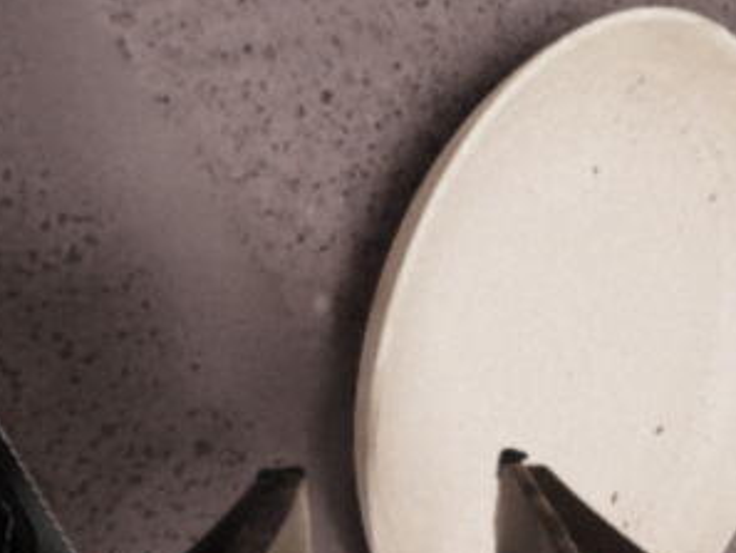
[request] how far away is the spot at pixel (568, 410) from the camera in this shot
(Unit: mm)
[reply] 236 millimetres
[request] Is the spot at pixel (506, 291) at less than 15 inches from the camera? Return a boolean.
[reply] True
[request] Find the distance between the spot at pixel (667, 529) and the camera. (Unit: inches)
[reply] 10.5 inches
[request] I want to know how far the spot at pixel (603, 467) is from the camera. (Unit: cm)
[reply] 25.3 centimetres
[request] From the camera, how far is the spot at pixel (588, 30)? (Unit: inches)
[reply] 6.7 inches
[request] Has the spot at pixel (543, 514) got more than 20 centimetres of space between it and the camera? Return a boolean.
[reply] False
